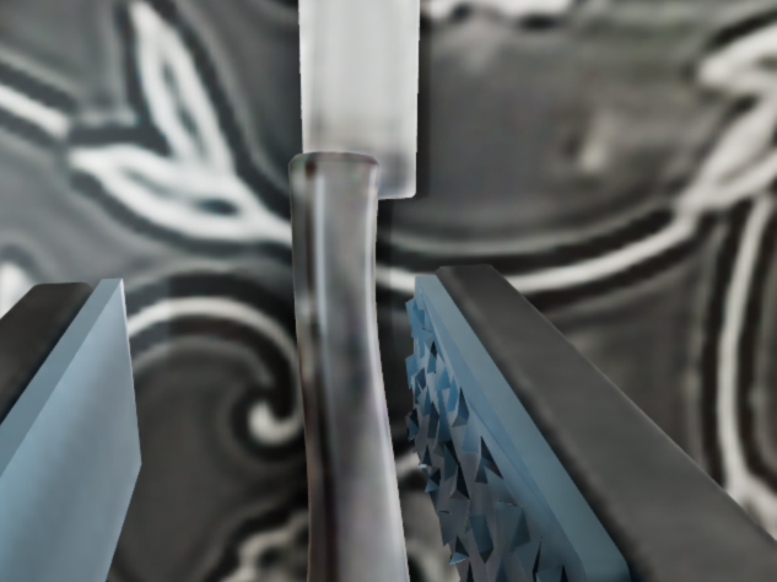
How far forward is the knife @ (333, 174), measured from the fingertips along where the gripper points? 2.1 cm
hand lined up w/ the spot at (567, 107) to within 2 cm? Nope
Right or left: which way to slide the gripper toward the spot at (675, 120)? Right
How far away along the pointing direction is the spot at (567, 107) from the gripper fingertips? 3.2 cm
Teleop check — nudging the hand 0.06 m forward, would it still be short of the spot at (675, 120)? Nope
